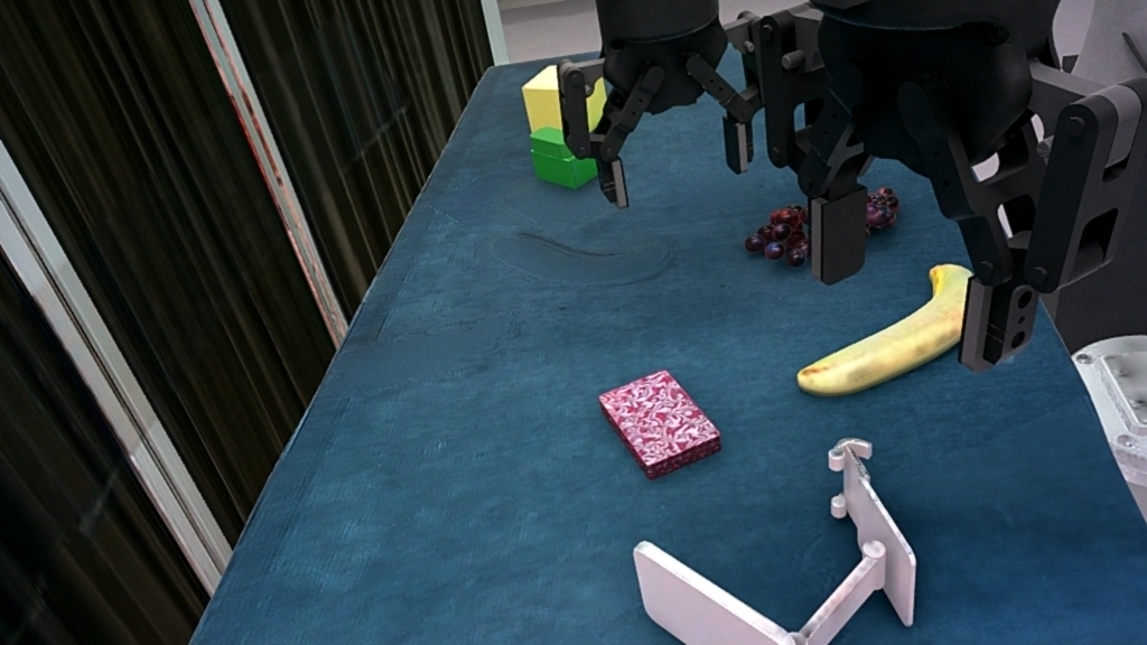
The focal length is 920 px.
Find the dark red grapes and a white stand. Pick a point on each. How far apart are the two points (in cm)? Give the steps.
Dark red grapes: at (790, 221), depth ≈ 82.9 cm
White stand: at (668, 586), depth ≈ 50.7 cm
Offset across the image ≈ 27.8 cm
Depth offset = 82.9 − 50.7 = 32.2 cm
Total distance = √(offset across the image² + depth offset²) = √(27.8² + 32.2²) = 42.5 cm
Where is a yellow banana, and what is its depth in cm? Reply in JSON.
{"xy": [883, 348], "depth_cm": 67.2}
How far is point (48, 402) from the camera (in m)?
0.92
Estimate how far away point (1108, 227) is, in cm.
26.5
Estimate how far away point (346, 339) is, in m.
0.86
